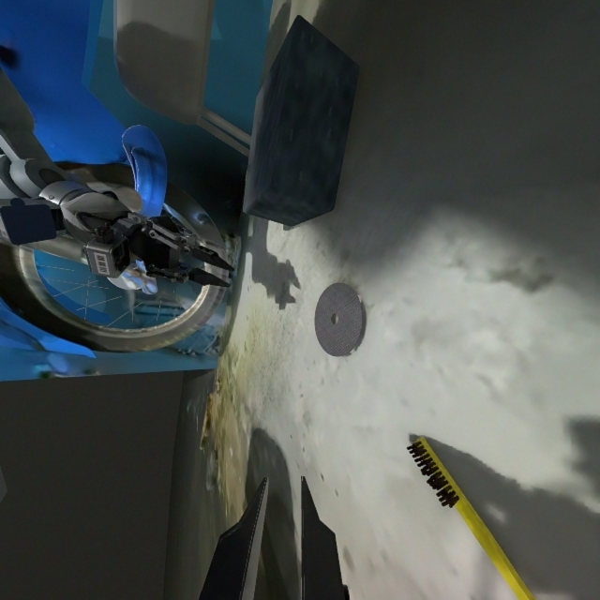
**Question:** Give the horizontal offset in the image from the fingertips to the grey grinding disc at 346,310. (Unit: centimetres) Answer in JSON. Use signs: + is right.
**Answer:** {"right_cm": 7.0}

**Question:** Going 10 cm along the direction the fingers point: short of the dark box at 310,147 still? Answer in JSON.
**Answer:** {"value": true}

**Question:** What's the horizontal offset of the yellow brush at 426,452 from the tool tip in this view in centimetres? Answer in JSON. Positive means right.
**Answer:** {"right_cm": 11.8}

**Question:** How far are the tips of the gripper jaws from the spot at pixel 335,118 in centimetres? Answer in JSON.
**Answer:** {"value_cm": 42.1}

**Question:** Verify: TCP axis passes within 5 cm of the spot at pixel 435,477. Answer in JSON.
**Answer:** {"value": false}

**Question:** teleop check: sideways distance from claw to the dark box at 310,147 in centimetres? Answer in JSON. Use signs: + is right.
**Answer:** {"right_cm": 2.3}

